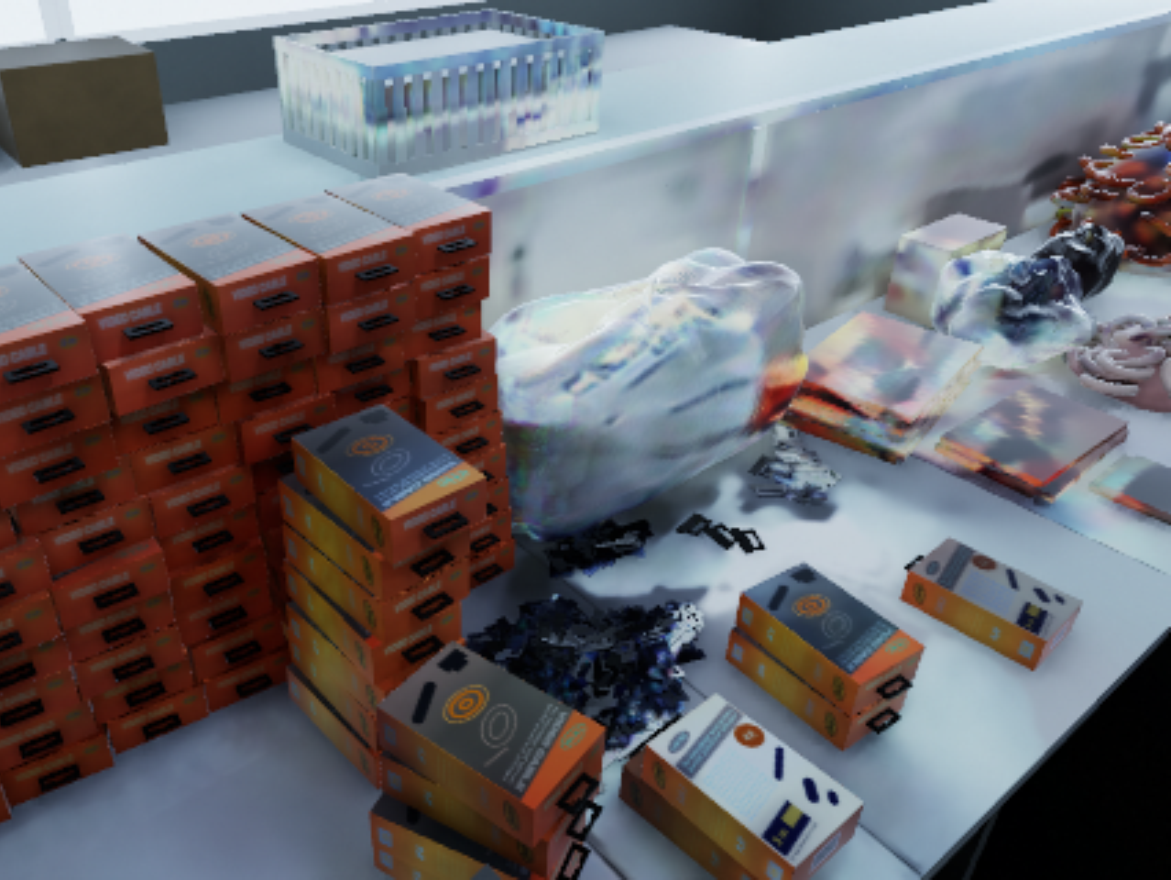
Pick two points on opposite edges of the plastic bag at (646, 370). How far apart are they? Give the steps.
Physical span ≈ 28.8 cm
Opposite edges: (620, 283), (680, 483)
Apparent span = √((680 − 620)² + (483 − 283)²) = 209 px
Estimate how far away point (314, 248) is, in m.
0.881
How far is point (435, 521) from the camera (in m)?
0.805
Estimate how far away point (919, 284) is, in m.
1.813
